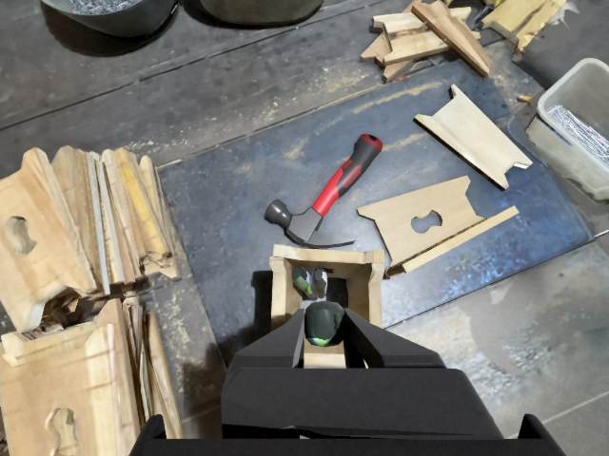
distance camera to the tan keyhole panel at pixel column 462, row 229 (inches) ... 17.9
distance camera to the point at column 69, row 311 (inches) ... 14.8
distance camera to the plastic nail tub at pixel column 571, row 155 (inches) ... 17.9
